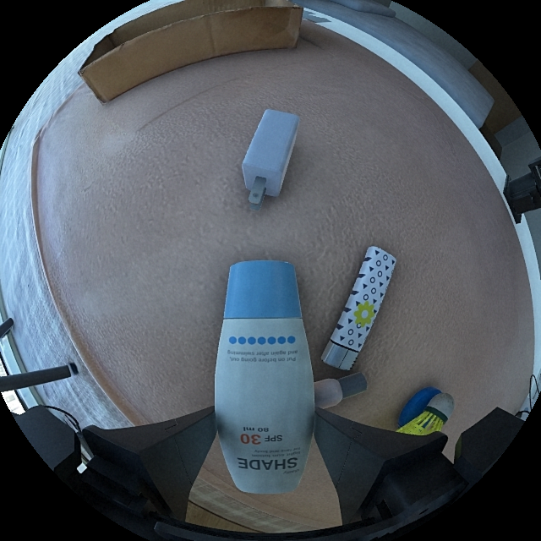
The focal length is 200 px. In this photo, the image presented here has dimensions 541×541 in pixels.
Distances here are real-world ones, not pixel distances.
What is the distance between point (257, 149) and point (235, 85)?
0.125m

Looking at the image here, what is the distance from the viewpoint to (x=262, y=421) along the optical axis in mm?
82

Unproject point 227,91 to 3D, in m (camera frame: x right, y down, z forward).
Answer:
(-0.041, -0.172, 0.140)

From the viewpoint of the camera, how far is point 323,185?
13.6cm

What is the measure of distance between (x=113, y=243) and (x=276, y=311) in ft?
0.457

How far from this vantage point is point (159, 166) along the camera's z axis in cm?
13.4

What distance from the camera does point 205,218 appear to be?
0.133m

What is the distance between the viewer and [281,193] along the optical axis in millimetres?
135

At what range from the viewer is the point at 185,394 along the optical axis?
0.411 ft

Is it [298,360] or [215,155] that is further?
[215,155]

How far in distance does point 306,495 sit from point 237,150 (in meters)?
0.343

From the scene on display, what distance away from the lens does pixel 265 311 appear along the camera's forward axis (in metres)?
0.098

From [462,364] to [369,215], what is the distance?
0.639ft

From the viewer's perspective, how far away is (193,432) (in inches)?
2.56

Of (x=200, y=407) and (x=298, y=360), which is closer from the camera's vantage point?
(x=298, y=360)

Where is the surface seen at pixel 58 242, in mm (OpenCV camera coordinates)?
(-219, -29, 127)
